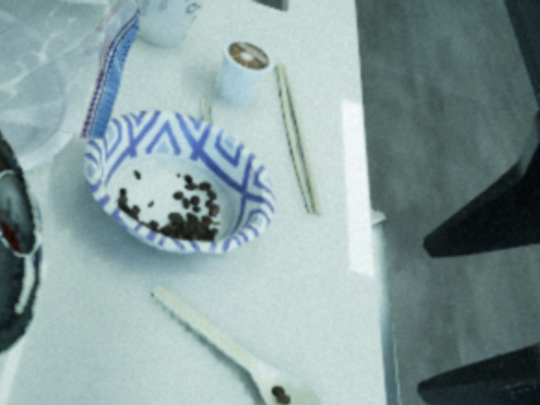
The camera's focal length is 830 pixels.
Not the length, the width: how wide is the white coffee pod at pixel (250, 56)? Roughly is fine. ~0.04 m
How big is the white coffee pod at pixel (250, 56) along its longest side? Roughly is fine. ~0.06 m
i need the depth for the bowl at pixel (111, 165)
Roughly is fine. ~0.66 m
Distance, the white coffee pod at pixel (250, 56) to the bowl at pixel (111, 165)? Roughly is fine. ~0.19 m
